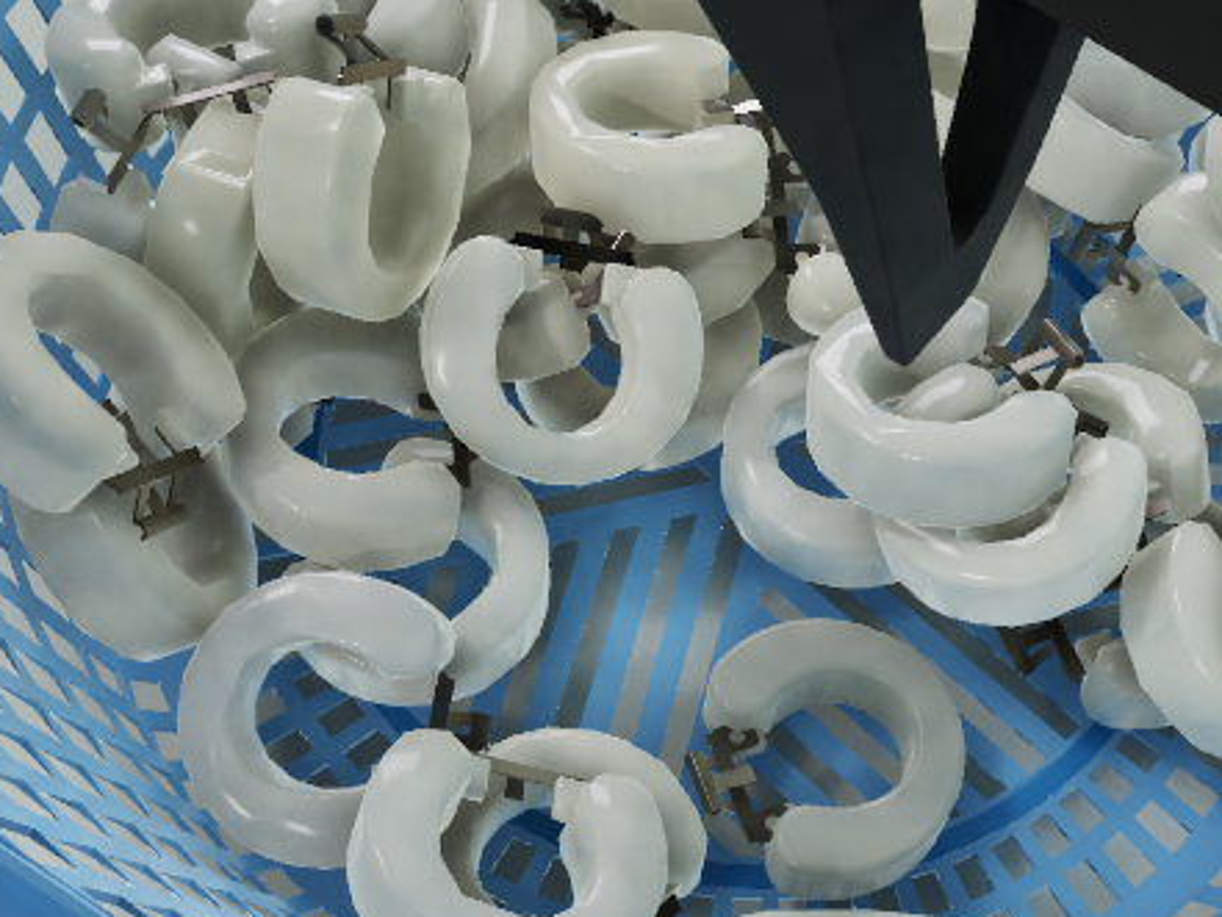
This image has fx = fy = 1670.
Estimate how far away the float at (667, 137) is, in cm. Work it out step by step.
True span ≈ 3.6 cm
Opposite edges: (532, 137), (766, 137)
Span in the image = 766 - 532 = 234 px
Distance from the camera = focal length · true span / span in the image = 1670 · 3.6 / 234 = 25.7 cm
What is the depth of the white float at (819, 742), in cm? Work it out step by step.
True span ≈ 4.1 cm
Opposite edges: (731, 651), (925, 853)
Span in the image = √((925 - 731)² + (853 - 651)²) = 280 px
Distance from the camera = focal length · true span / span in the image = 1670 · 4.1 / 280 = 24.5 cm
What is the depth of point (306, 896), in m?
0.240
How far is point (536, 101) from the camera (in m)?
0.255
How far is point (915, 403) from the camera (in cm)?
25.3
